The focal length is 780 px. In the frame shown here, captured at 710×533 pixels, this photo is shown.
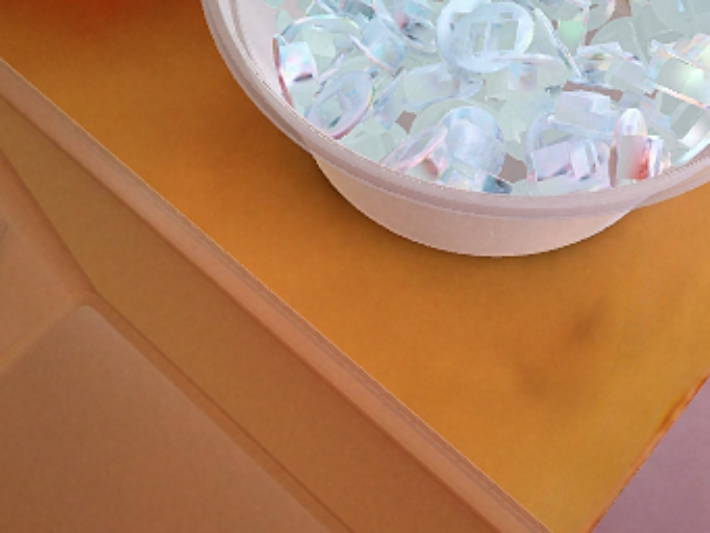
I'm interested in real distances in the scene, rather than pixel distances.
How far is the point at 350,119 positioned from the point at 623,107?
11.2 centimetres

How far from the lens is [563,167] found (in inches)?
10.87

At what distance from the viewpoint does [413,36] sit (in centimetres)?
32.2

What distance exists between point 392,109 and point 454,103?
3.1 cm

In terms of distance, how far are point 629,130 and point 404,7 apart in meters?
0.105

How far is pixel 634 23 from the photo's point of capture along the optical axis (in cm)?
35.1

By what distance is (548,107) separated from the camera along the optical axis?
31.9cm

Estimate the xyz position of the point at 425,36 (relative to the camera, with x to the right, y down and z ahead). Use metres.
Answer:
(0.030, -0.097, 0.325)

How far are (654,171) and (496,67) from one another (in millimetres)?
71

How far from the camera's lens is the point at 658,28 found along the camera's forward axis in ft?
1.081

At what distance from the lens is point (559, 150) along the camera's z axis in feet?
0.919

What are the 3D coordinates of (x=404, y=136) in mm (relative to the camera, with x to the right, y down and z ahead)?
(23, -61, 361)

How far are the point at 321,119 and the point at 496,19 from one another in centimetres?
8.0

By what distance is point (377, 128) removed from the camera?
1.056 ft

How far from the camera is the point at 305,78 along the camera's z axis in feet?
0.965

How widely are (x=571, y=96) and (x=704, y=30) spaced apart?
0.076 meters

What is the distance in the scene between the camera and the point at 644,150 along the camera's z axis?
0.881 ft

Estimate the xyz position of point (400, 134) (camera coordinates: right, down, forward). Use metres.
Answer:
(0.021, -0.062, 0.362)
